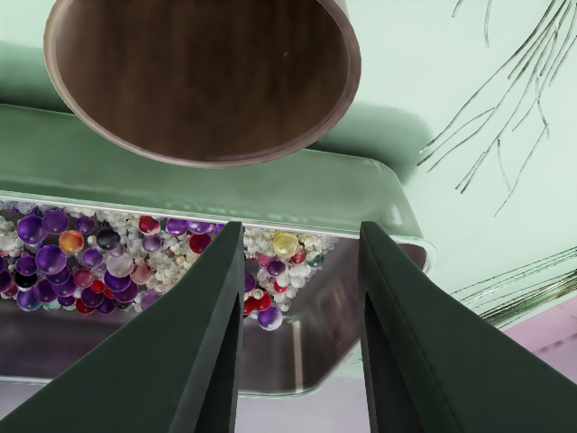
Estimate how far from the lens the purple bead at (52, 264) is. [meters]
0.323 m
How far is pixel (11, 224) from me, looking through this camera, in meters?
0.311 m
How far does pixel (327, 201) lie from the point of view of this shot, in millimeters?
244 mm
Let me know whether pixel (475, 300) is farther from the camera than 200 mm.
Yes
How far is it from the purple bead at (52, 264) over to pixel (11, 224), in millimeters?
28 mm
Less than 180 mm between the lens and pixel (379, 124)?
No
